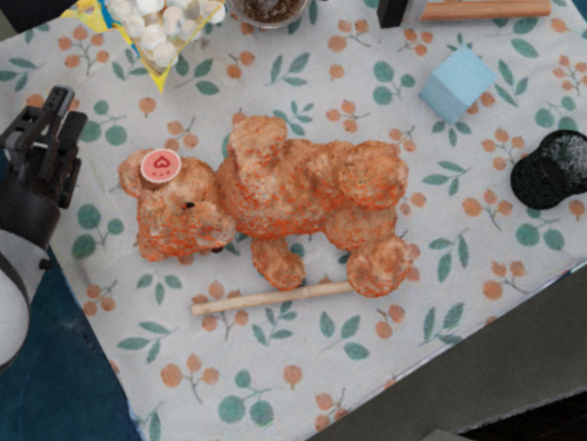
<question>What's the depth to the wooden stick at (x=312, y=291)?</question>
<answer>Around 812 mm</answer>
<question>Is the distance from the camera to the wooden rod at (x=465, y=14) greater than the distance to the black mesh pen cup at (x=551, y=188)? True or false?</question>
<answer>True</answer>
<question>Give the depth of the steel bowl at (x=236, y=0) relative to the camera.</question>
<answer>Around 904 mm</answer>
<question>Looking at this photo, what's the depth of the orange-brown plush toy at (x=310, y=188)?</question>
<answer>Around 748 mm</answer>
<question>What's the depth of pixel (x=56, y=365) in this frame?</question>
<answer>Around 786 mm</answer>
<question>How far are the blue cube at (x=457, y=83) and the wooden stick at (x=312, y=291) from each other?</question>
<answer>Around 354 mm</answer>
